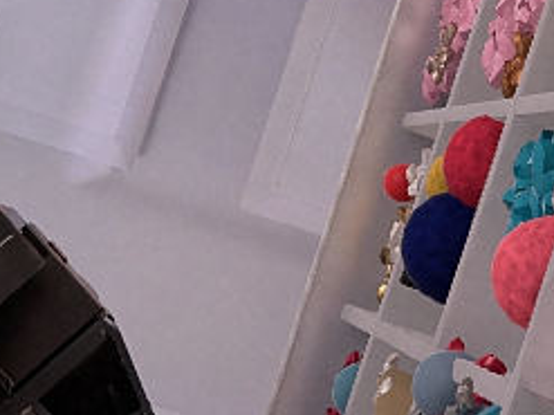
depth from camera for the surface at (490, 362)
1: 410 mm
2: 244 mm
2

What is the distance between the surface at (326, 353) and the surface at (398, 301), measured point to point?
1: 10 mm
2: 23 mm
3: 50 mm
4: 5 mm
3

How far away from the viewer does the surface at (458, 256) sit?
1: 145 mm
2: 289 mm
2

